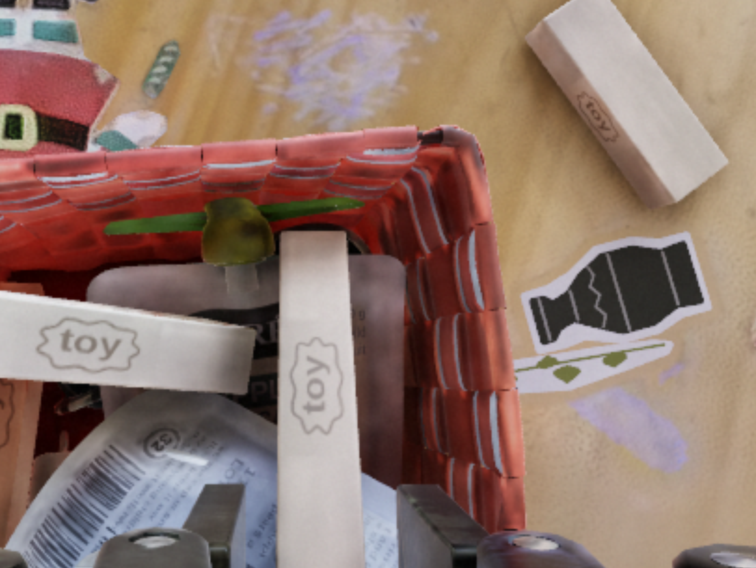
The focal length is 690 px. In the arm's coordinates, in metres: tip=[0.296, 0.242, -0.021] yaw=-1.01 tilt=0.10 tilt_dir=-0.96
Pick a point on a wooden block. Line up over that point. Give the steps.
Wooden block: pixel (79, 334)
Spot straight below the gripper: (301, 509)
Gap right in the image ≈ -0.044 m
Gap up in the image ≈ 0.035 m
Image right, in the arm's axes = (cos(yaw), sin(yaw)) = (cos(-1.01), sin(-1.01)) = (0.532, -0.847)
Image up, in the arm's axes = (-sin(yaw), cos(yaw)) = (0.847, 0.532)
Move = gap right × image right + gap up × image up = -0.044 × (0.532, -0.847) + 0.035 × (0.847, 0.532) = (0.006, 0.056) m
Target = tip + move = (0.296, 0.242) + (0.006, 0.056) = (0.302, 0.298) m
Distance to move = √(0.006² + 0.056²) = 0.056 m
Already lined up (within 0.02 m)? 0.056 ≥ 0.02, so no
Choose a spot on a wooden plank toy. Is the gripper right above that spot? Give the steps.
Wooden plank toy: pixel (611, 90)
Spot straight below the gripper: (301, 509)
Gap right in the image ≈ 0.113 m
Gap up in the image ≈ 0.116 m
Image right, in the arm's axes = (cos(yaw), sin(yaw)) = (cos(-1.01), sin(-1.01)) = (0.532, -0.847)
Image up, in the arm's axes = (-sin(yaw), cos(yaw)) = (0.847, 0.532)
Move = gap right × image right + gap up × image up = 0.113 × (0.532, -0.847) + 0.116 × (0.847, 0.532) = (0.158, -0.034) m
Target = tip + move = (0.296, 0.242) + (0.158, -0.034) = (0.454, 0.208) m
Distance to move = √(0.158² + (-0.034)²) = 0.162 m
Lined up (within 0.02 m)? 0.162 ≥ 0.02, so no
